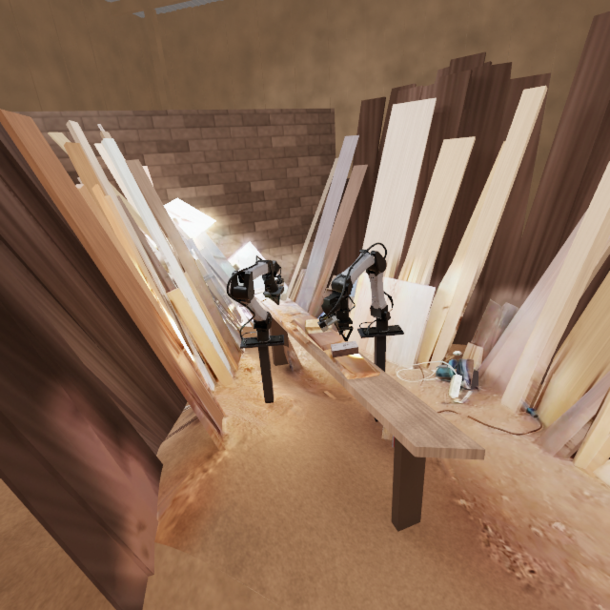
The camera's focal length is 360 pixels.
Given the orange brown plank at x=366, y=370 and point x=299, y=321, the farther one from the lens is point x=299, y=321.
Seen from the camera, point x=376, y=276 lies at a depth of 5.5 feet.
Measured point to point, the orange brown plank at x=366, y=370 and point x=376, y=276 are 1.5 feet apart.
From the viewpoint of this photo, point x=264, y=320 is 5.8 feet away.
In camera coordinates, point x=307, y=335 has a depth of 6.1 feet.
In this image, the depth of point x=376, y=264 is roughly 5.4 feet.
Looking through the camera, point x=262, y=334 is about 5.9 feet away.
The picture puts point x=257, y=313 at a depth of 5.6 feet.
